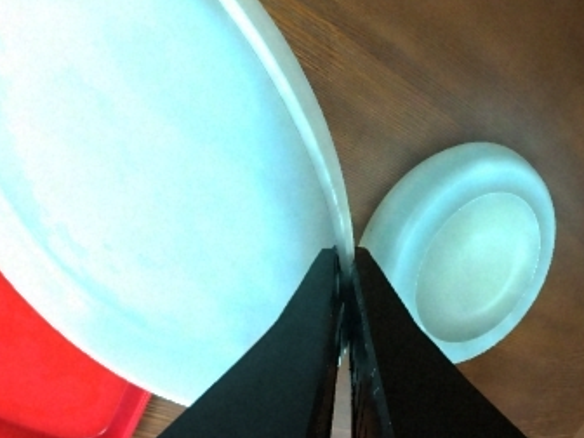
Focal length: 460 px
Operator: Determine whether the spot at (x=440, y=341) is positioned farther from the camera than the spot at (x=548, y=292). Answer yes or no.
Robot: no
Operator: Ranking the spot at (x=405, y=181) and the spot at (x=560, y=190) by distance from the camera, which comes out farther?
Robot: the spot at (x=560, y=190)
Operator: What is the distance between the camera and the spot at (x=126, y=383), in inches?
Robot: 11.5 inches
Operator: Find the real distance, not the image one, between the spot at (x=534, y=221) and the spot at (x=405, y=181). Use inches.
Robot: 4.6 inches
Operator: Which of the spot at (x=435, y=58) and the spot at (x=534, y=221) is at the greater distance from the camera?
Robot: the spot at (x=534, y=221)
